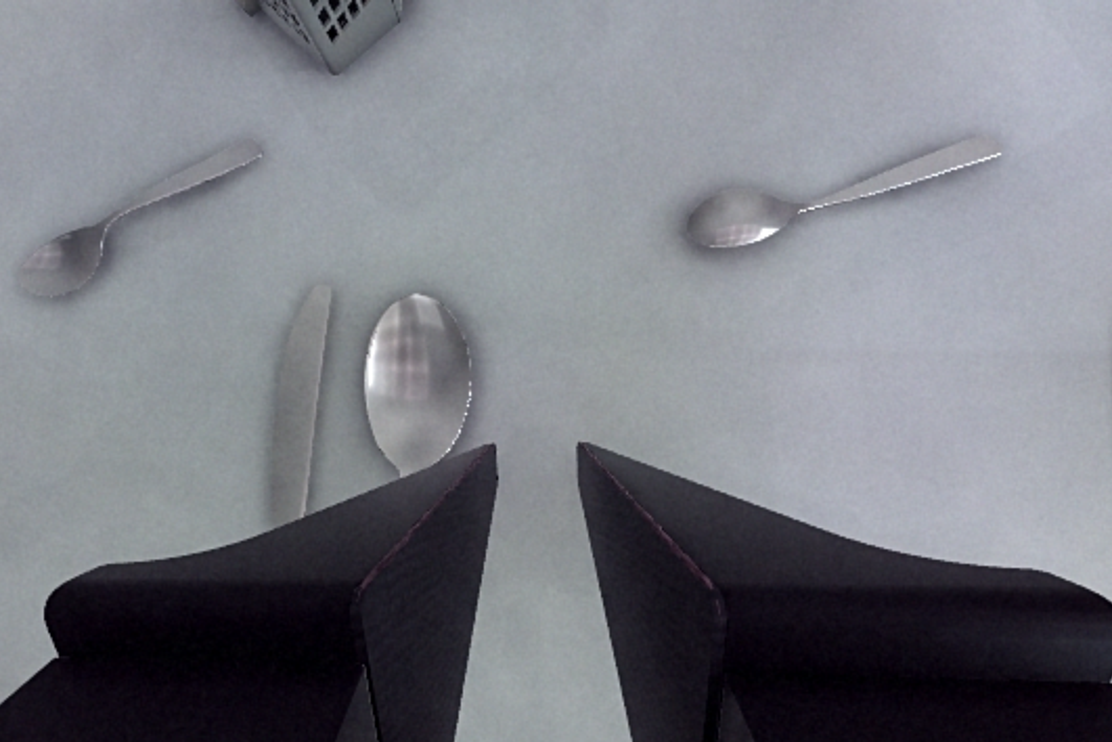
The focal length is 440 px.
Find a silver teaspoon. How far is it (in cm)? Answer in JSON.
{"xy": [757, 223], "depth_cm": 17.4}
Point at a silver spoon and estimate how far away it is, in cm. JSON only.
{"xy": [396, 388], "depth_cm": 18.6}
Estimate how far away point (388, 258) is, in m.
0.200
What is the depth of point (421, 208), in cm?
20.3
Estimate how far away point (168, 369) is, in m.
0.200
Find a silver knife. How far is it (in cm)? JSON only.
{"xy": [298, 451], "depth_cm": 18.5}
